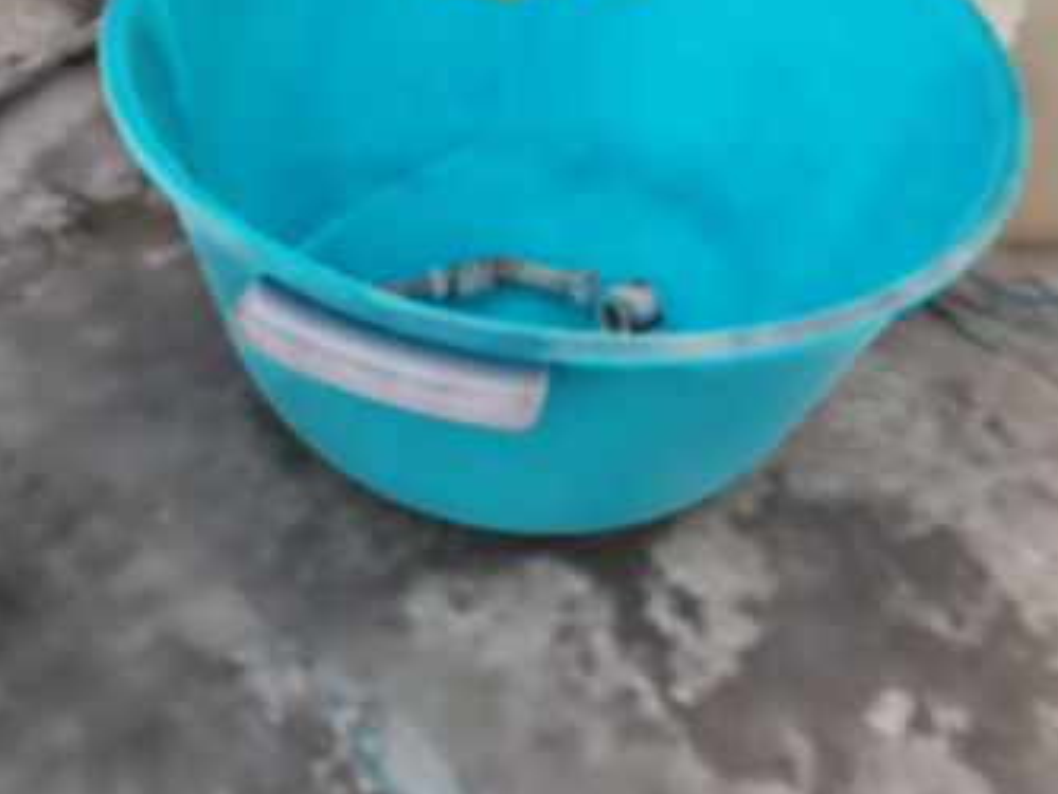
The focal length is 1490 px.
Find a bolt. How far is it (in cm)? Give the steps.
Location: (529, 271)
Endpoints: (495, 254), (594, 290)
Size in the image = √((594 - 495)² + (290 - 254)²) = 105 px
True size ≈ 4.1 cm
Depth = focal length · true size / size in the image = 1490 · 4.1 / 105 = 58.2 cm
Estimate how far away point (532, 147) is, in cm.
62.4
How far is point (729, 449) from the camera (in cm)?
43.8
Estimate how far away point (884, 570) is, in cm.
48.2
